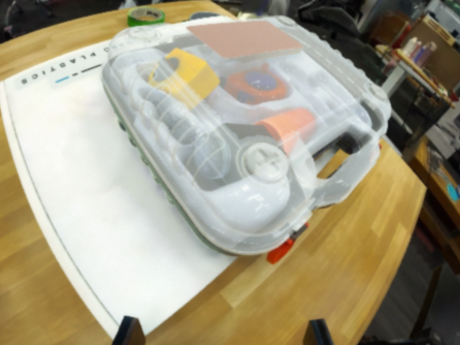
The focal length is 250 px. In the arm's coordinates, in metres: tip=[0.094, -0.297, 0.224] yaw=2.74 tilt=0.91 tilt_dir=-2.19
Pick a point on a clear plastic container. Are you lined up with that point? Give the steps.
Clear plastic container: pixel (169, 87)
Spot straight below the gripper: (187, 315)
Gap right in the picture ~ -0.047 m
Gap up in the picture ~ 0.128 m
Picture right, in the arm's axes = (cos(yaw), sin(yaw)) = (cos(2.74), sin(2.74)) = (-0.920, 0.391)
Picture up, in the arm's axes = (-sin(yaw), cos(yaw)) = (-0.391, -0.920)
Move = gap right * picture right + gap up * picture up = -0.047 * (-0.920, 0.391) + 0.128 * (-0.391, -0.920) = (-0.007, -0.136) m
Target = tip + move = (0.094, -0.297) + (-0.007, -0.136) = (0.087, -0.433) m
Distance to move = sqrt((-0.007)**2 + (-0.136)**2) = 0.136 m
Lined up (within 0.02 m)? 0.136 >= 0.02, so no
